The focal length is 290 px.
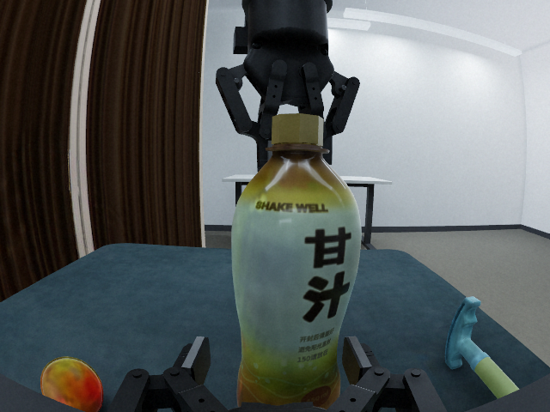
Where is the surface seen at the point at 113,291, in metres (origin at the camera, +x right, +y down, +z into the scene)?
(-0.247, 0.131, 0.376)

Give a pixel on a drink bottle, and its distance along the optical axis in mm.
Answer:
[290,285], 120 mm

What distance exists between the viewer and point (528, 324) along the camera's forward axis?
3.840ft

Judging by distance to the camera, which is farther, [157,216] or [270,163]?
[157,216]

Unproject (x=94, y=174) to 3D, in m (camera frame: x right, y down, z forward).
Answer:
(-0.482, -0.084, 0.655)

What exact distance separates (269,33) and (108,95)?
0.666 meters

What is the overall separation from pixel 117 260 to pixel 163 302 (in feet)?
0.723

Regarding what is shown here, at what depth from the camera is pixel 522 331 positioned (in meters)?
1.118

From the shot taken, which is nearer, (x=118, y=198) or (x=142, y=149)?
(x=118, y=198)

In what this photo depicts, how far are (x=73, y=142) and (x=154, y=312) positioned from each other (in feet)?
1.741

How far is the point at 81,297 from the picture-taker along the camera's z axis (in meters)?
0.342

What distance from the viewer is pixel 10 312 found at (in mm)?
256

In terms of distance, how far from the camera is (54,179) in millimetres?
564

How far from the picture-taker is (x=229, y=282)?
0.440 metres

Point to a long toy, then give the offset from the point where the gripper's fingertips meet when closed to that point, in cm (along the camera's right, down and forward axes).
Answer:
[454, 355], offset (17.1, 5.3, 4.0)

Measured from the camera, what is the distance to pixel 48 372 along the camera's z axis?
0.137 m

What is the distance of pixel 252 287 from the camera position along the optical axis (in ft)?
0.420

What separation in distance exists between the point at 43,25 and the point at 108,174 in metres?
0.466

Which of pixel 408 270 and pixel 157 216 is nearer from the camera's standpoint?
pixel 408 270
